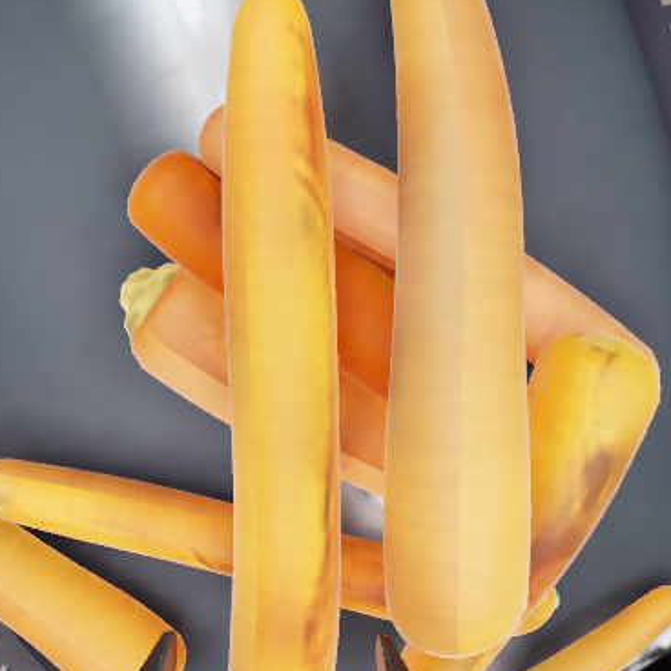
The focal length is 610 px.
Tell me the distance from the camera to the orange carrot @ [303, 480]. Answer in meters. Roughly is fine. Around 0.15 m.
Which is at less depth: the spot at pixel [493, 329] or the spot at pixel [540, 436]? Closer: the spot at pixel [493, 329]
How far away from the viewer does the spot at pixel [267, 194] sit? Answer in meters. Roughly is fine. I'd say 0.13 m.
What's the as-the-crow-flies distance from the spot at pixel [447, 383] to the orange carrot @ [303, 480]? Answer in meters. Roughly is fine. Approximately 0.04 m.
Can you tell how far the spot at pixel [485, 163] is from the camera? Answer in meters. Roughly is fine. The camera is 0.14 m from the spot at pixel [485, 163].
